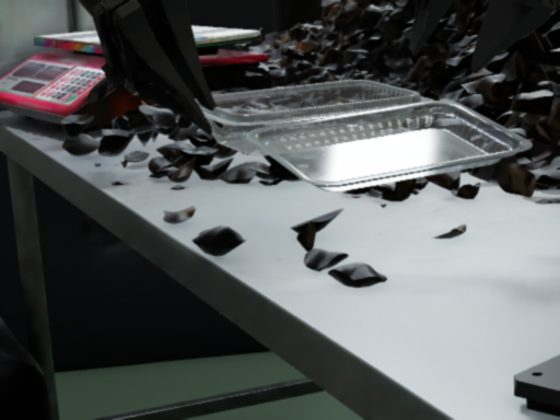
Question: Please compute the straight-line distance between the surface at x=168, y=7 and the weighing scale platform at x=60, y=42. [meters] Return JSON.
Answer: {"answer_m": 1.0}

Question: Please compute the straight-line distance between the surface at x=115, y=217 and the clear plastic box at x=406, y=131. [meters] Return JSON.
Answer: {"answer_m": 0.5}

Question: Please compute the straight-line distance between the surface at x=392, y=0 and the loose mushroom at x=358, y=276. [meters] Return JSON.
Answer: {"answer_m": 1.0}

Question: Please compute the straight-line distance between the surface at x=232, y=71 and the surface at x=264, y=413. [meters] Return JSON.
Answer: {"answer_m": 1.2}

